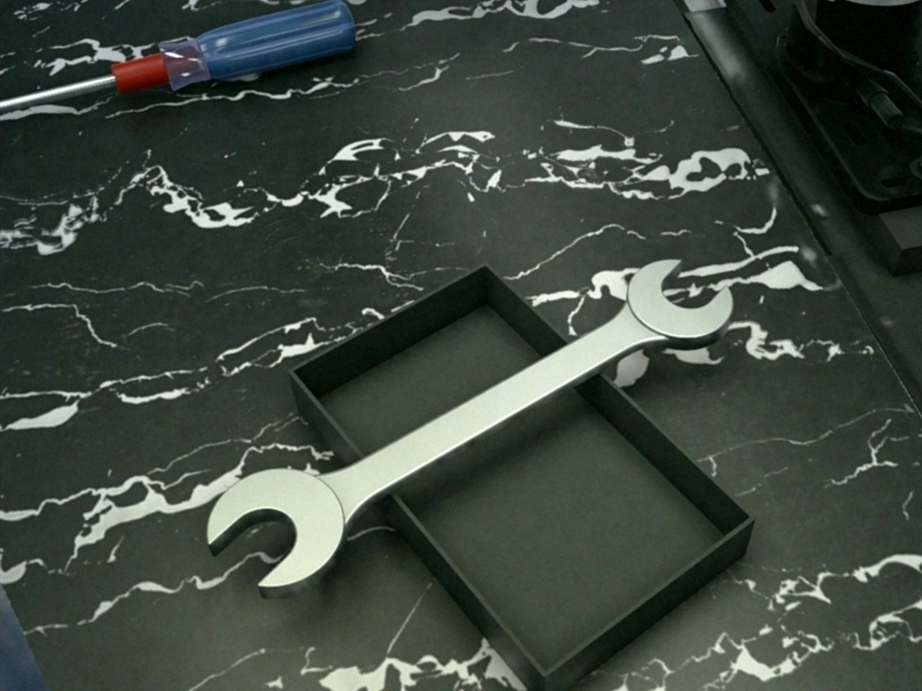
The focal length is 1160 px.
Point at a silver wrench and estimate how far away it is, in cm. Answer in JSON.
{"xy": [237, 508], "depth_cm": 39.7}
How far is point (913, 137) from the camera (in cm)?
52.4
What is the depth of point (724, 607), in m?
0.413
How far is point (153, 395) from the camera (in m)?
0.470
